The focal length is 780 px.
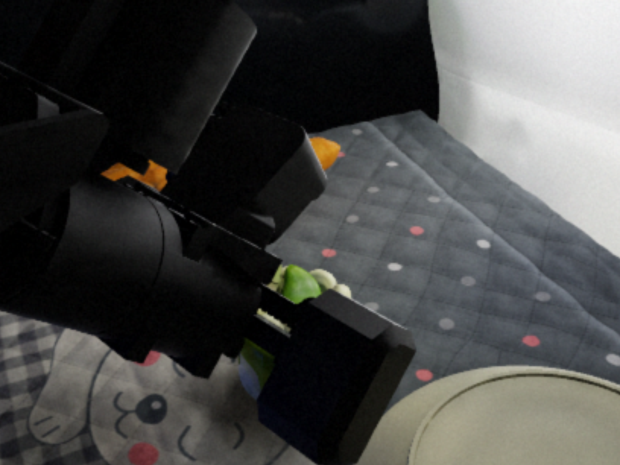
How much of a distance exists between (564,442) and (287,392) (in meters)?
0.14

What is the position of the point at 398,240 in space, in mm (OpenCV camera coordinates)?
(62, 6, 547)

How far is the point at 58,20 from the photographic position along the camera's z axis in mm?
251

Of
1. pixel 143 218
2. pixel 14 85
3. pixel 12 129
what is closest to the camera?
pixel 12 129

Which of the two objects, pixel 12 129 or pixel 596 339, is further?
pixel 596 339

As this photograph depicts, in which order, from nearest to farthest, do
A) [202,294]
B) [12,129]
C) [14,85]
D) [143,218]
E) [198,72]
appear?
[12,129], [14,85], [198,72], [143,218], [202,294]

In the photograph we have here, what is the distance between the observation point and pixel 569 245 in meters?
0.54

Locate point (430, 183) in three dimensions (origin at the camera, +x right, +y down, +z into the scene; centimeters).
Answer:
(9.5, -3.9, 61.2)

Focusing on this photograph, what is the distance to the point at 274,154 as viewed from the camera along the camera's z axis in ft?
1.07

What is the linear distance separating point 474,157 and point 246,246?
1.248 feet

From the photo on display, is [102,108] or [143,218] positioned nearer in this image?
[102,108]

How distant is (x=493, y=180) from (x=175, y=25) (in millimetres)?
410

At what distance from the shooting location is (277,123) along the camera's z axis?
336 millimetres

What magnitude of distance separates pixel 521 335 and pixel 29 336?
29.3cm

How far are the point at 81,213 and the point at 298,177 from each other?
4.06 inches

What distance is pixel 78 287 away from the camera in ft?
0.86

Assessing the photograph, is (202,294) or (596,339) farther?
(596,339)

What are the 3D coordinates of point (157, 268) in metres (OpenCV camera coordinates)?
(-0.055, 0.013, 0.285)

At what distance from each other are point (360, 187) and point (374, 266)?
0.10 meters

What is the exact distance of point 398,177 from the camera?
2.038ft

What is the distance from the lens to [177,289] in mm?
295

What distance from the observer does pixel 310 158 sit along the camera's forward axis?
331 mm

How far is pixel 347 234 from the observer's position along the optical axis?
1.816 ft
